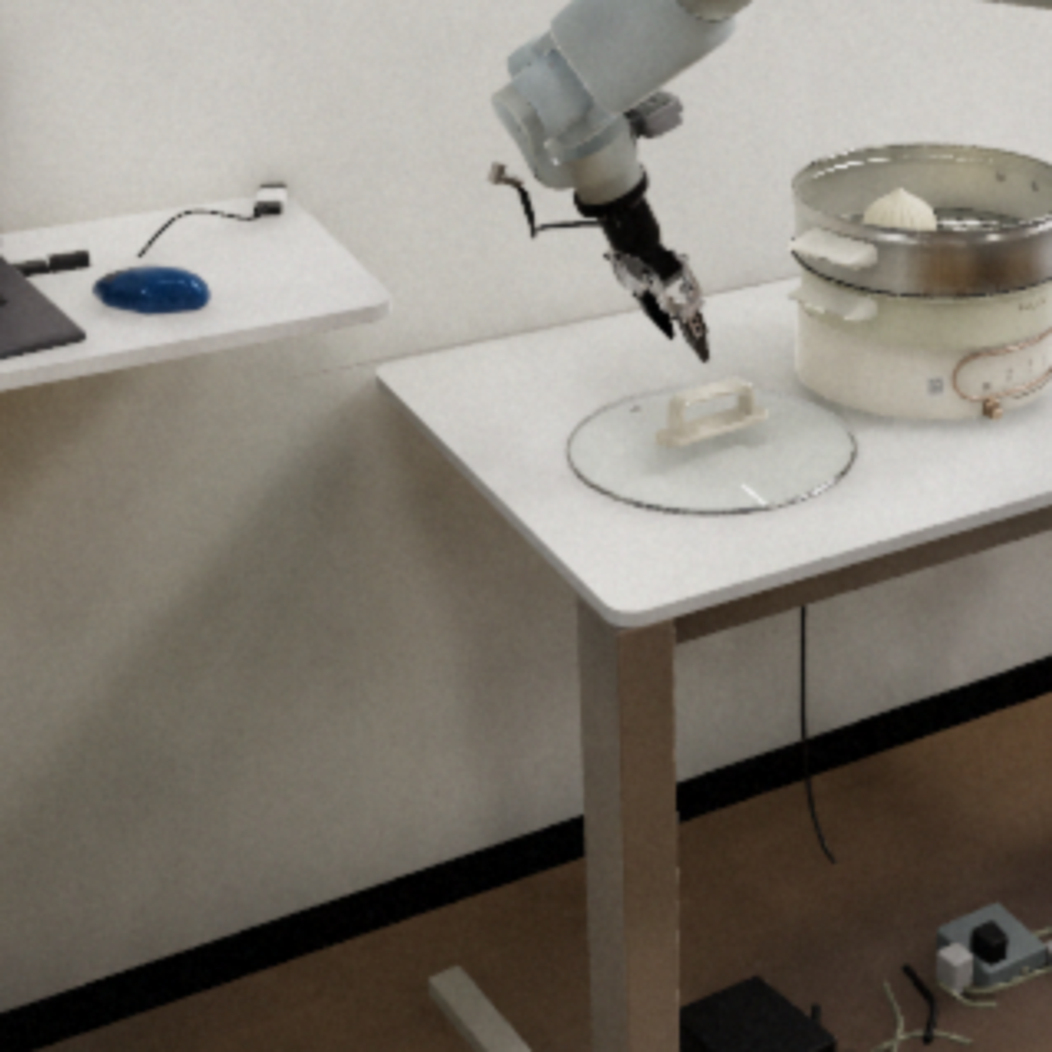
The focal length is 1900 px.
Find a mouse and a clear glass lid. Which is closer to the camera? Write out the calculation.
Mouse: at (150, 278), depth ≈ 161.1 cm
Clear glass lid: at (713, 453), depth ≈ 180.6 cm
Depths: 161.1 < 180.6
Answer: mouse
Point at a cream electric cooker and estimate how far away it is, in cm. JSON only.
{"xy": [941, 328], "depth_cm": 186.8}
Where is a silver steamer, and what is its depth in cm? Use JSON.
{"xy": [977, 262], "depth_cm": 183.9}
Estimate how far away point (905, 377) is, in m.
1.901
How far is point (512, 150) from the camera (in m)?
2.048
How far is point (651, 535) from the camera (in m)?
1.699
